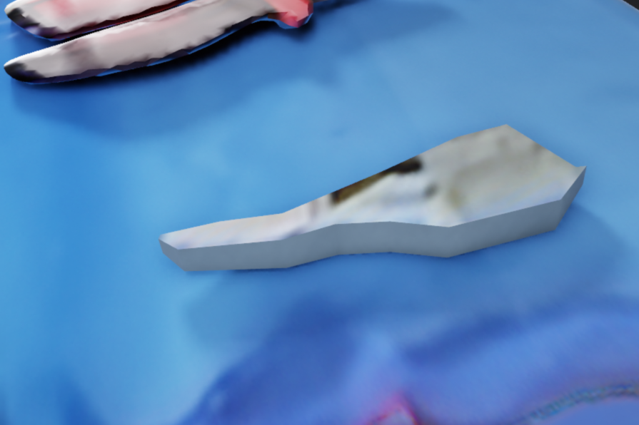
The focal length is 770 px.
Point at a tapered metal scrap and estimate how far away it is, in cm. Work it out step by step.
Location: (489, 178)
Edge pixels: (180, 267), (573, 165)
Size in the image = sqrt((573 - 180)^2 + (267 - 165)^2) = 406 px
True size ≈ 10.9 cm
Distance = focal length * true size / size in the image = 770 * 10.9 / 406 = 20.7 cm
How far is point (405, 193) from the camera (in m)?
0.204
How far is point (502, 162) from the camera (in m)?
0.212
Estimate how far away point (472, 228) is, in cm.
19.8
